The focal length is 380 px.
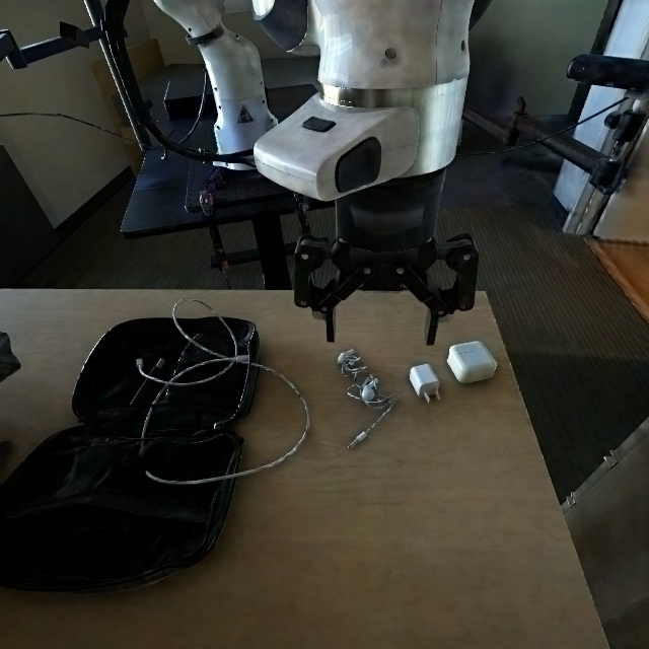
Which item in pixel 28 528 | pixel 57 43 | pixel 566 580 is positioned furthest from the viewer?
pixel 57 43

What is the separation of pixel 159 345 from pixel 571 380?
1.391 meters

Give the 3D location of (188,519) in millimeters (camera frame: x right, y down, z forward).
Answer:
(-124, 177, 347)

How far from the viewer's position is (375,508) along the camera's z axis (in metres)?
0.370

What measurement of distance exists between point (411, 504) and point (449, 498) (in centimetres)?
3.8

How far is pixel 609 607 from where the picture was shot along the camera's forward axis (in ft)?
2.002

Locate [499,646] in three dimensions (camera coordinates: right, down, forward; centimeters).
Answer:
(13.3, 24.6, 29.2)

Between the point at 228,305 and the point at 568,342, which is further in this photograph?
the point at 568,342

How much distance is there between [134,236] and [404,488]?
726mm

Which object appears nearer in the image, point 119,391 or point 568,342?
point 119,391

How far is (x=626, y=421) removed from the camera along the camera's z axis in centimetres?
123.4

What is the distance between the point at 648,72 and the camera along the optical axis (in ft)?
1.466

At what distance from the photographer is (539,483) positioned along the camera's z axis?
0.378 metres

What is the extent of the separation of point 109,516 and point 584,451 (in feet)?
4.263

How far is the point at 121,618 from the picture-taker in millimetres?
318

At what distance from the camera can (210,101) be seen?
1.308 meters

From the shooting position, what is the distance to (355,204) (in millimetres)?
252

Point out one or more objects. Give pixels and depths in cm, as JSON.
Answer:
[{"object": "small white charger", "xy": [423, 374], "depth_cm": 45.1}, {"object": "white charging cable", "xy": [140, 363], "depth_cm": 50.5}, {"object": "white tangled strands", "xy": [367, 391], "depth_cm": 43.9}]
